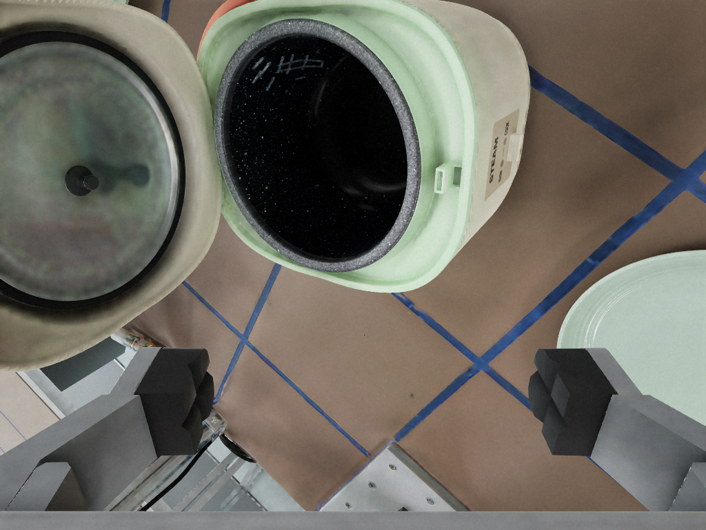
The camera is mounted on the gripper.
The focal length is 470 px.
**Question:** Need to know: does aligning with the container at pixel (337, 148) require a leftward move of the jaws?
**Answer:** yes

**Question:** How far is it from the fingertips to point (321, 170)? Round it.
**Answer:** Looks like 28 cm.

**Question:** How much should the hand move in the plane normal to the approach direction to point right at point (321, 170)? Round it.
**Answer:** Move 3 cm left and 3 cm down.

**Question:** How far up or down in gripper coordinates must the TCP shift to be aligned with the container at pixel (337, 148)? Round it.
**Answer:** Shift 2 cm down.

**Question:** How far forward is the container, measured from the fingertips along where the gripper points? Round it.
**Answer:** Around 28 cm forward.

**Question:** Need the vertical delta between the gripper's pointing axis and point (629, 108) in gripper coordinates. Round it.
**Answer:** Just 2 cm up.

